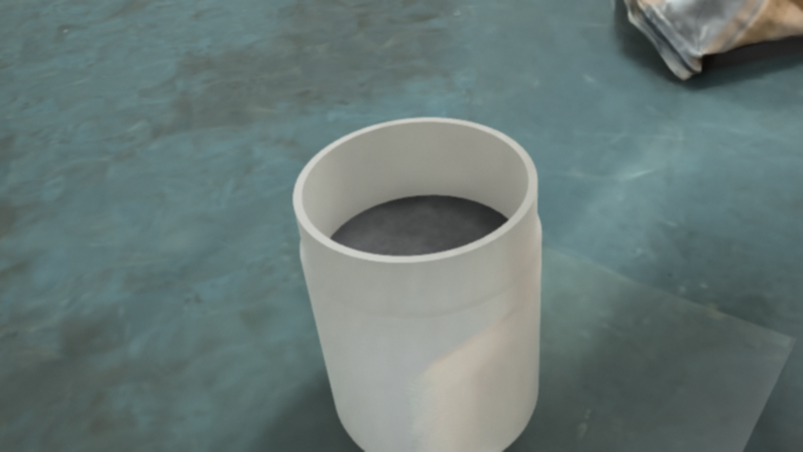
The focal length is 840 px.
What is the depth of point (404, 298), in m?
0.167
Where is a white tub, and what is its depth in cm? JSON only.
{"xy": [394, 348], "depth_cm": 17.6}
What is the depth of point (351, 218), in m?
0.210
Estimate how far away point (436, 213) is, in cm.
20.9
